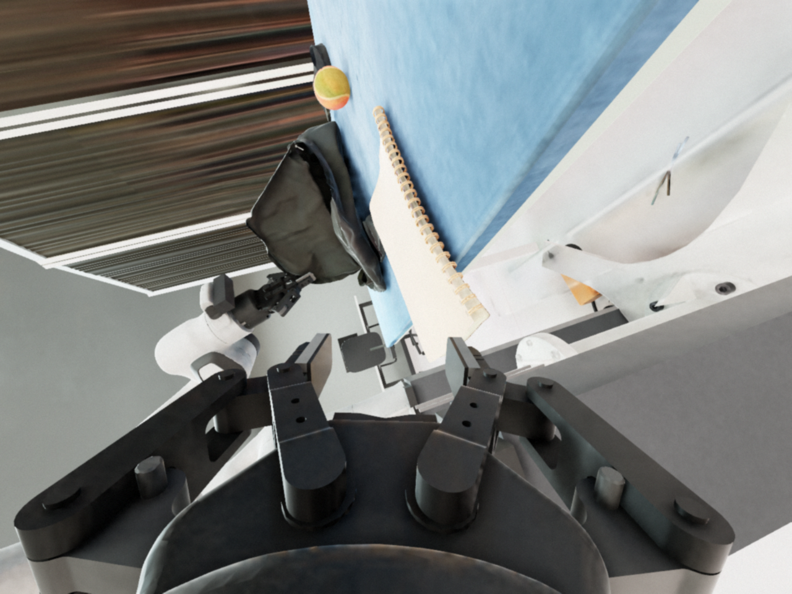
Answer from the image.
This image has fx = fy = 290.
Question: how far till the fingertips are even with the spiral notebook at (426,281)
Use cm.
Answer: Approx. 9.9 centimeters.

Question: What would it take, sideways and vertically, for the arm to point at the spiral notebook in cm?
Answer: Needs 3.0 centimeters right and 2.0 centimeters up to point at the spiral notebook.

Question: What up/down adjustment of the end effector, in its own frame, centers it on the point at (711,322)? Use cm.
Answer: The gripper's vertical error to the point at (711,322), expressed in its own frame, is 3.8 centimeters down.

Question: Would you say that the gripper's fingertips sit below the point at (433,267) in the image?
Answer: Yes.

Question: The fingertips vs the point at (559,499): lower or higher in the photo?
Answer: The fingertips are higher in the photo.

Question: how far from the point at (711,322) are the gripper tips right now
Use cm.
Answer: I estimate 38.7 centimeters.

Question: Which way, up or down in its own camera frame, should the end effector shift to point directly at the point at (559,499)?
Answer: Down in the wrist-cam view.

